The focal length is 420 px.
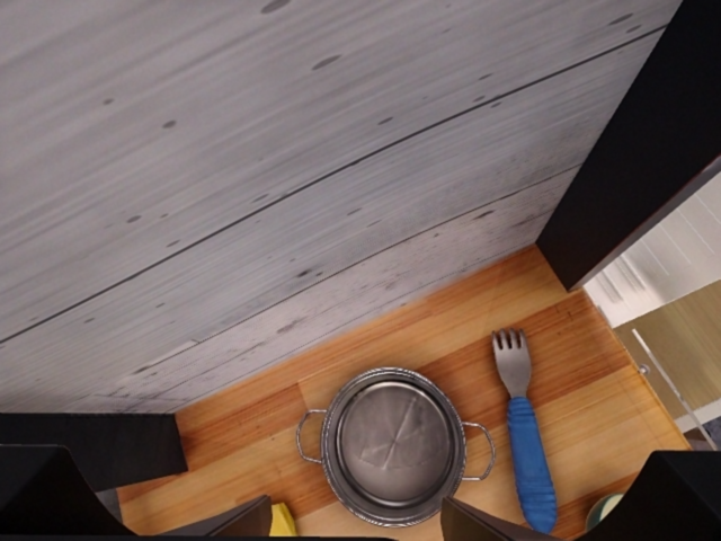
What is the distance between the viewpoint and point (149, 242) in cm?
14.1

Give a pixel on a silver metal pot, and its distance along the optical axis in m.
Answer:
(380, 415), 0.320 m

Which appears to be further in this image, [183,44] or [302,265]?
[302,265]

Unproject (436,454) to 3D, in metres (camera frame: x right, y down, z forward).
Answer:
(0.055, 0.133, 0.305)

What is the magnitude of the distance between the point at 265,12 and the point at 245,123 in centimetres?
3.1

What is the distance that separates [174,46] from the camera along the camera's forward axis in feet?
0.29

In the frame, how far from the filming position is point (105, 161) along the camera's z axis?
10.6 cm

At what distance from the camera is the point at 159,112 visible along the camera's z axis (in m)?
0.10

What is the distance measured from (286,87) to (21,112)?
58 millimetres

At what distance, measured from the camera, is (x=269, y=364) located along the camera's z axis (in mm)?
339

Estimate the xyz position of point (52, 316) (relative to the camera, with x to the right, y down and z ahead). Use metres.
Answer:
(-0.111, 0.016, 0.152)

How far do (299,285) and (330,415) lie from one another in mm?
121

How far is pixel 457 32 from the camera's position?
0.12 m

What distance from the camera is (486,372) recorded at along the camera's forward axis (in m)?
0.32

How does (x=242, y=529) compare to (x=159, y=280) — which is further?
(x=159, y=280)

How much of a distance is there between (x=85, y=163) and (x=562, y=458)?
0.32 m

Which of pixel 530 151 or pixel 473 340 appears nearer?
pixel 530 151

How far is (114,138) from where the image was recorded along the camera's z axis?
0.10 meters
